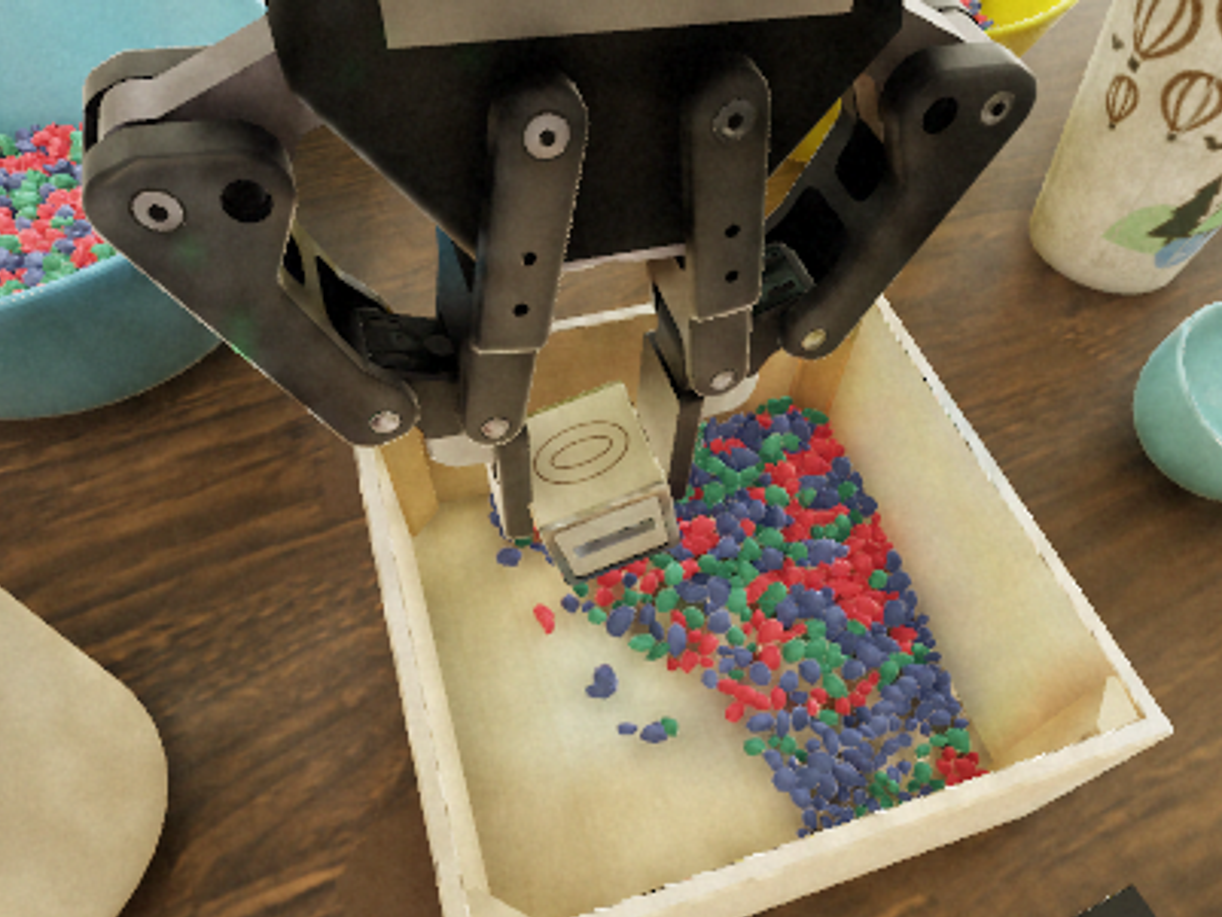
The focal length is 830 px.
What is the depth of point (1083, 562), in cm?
24.4
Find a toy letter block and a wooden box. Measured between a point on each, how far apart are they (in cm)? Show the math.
Toy letter block: at (611, 473), depth ≈ 17.8 cm
Wooden box: at (507, 750), depth ≈ 20.0 cm
Offset across the image ≈ 7.0 cm
Depth offset = 20.0 - 17.8 = 2.2 cm
Straight-line distance = sqrt(offset across the image^2 + depth offset^2) = sqrt(7.0^2 + 2.2^2) = 7.3 cm
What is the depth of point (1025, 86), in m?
0.127
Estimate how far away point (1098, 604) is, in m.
0.237
